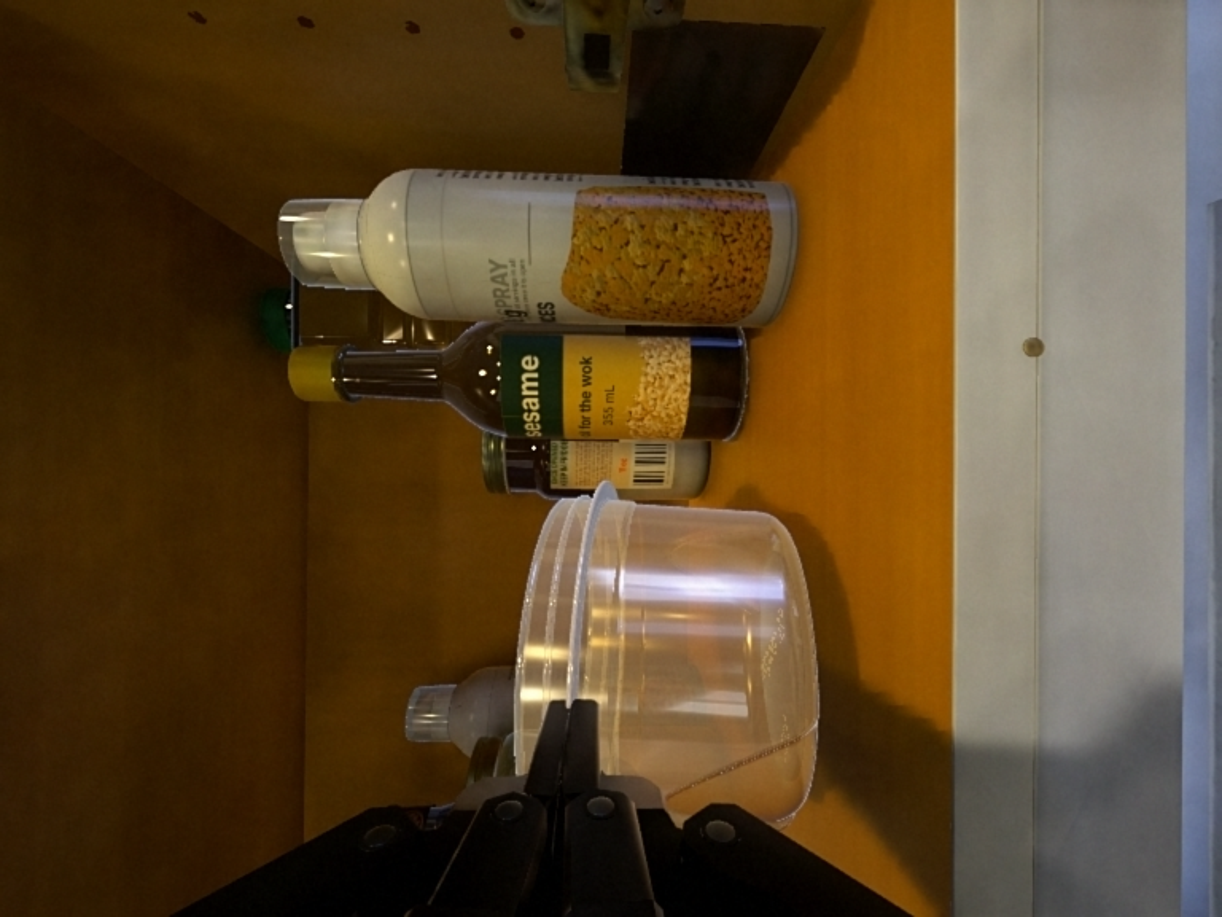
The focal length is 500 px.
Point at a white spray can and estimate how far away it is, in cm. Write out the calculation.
Location: (420, 263)
Opposite edges: (278, 239), (796, 257)
Size in pixels = sqrt((796 - 278)^2 + (257 - 239)^2) = 518 px
True size: about 19.3 cm
Depth = focal length * true size / size in pixels = 500 * 19.3 / 518 = 18.6 cm
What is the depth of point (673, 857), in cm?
7.7
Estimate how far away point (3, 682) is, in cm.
18.0
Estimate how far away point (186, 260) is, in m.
0.26
